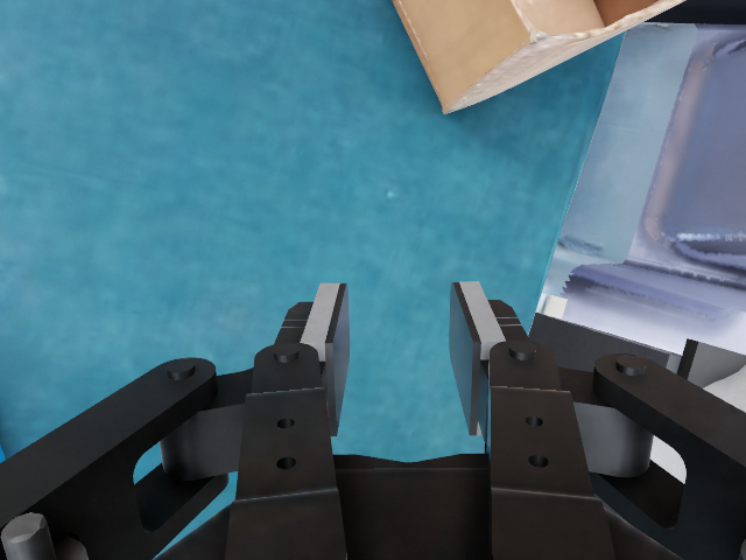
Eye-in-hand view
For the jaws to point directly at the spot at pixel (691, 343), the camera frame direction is down.
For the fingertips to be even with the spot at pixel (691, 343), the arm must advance 0.273 m.
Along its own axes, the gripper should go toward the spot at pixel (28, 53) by 0.224 m to the left and 0.061 m up.
